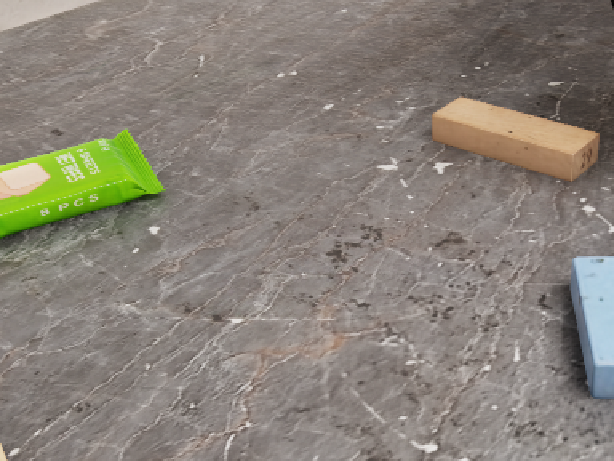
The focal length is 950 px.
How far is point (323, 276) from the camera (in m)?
0.372
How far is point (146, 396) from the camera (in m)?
0.319
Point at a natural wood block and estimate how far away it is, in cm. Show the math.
Location: (558, 148)
Endpoints: (431, 115), (596, 160)
Size in the image = √((596 − 431)² + (160 − 115)²) = 171 px
Actual size ≈ 8.0 cm
Depth = focal length × actual size / size in the image = 950 × 8.0 / 171 = 44.4 cm
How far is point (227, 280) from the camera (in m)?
0.374
